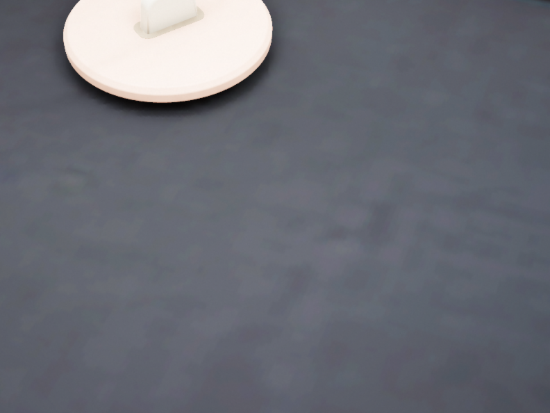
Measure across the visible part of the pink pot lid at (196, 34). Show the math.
True span ≈ 9.7 cm
Edge pixels: (63, 34), (272, 34)
Apparent span = 272 - 63 = 209 px
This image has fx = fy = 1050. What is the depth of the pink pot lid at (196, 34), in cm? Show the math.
Depth = focal length · true span / apparent span = 1050 · 9.7 / 209 = 48.7 cm
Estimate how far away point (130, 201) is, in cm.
43.3
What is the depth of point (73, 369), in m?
0.373
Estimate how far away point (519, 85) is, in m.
0.478
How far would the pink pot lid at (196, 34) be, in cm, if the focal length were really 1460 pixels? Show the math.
Depth = focal length · true span / apparent span = 1460 · 9.7 / 209 = 67.8 cm
